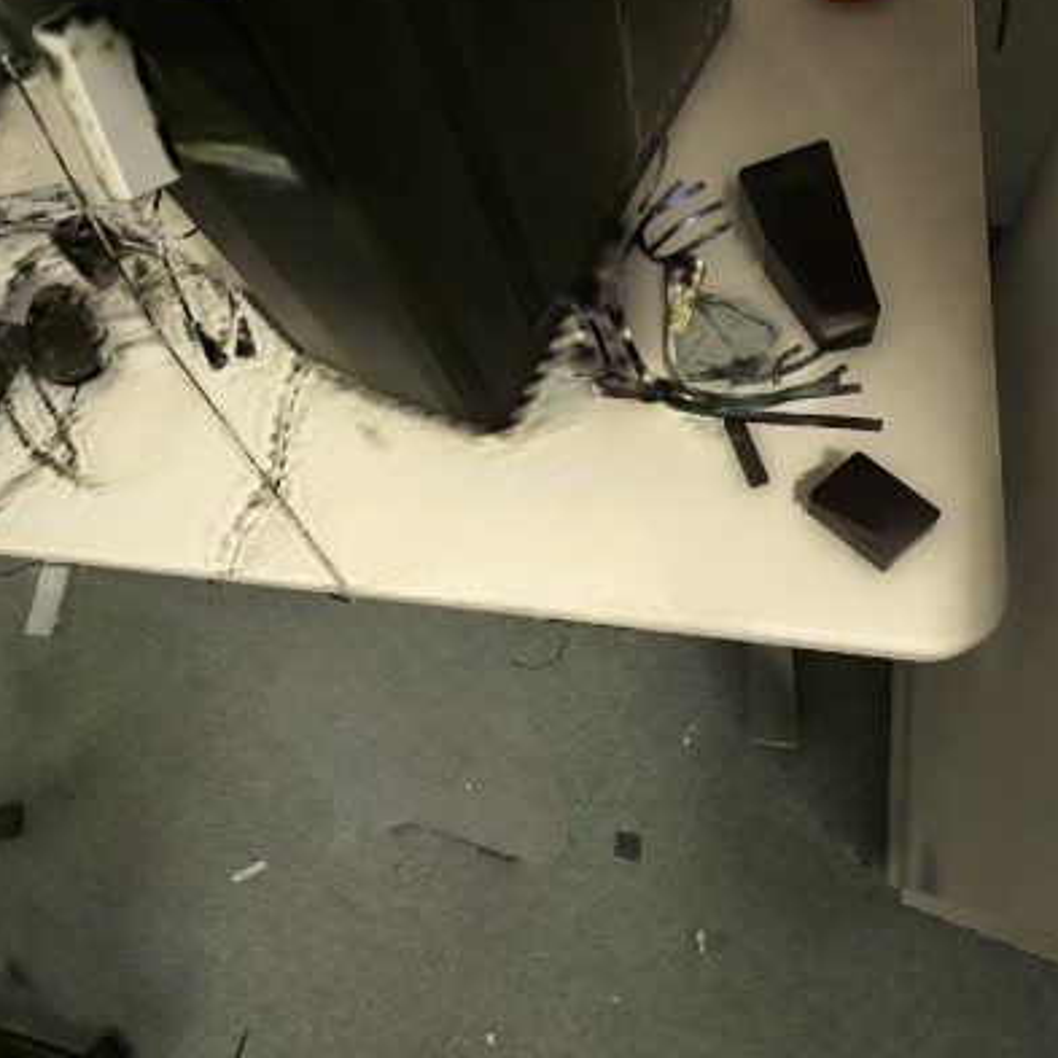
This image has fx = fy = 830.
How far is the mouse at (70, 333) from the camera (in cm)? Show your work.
Physical size ≈ 7.6 cm
Opposite edges: (28, 355), (102, 318)
Size in the image = √((102 - 28)² + (355 - 318)²) = 83 px
Depth = focal length · physical size / size in the image = 830 · 7.6 / 83 = 76.0 cm
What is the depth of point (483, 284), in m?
0.535
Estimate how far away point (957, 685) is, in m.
0.801
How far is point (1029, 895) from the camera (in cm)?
56.2
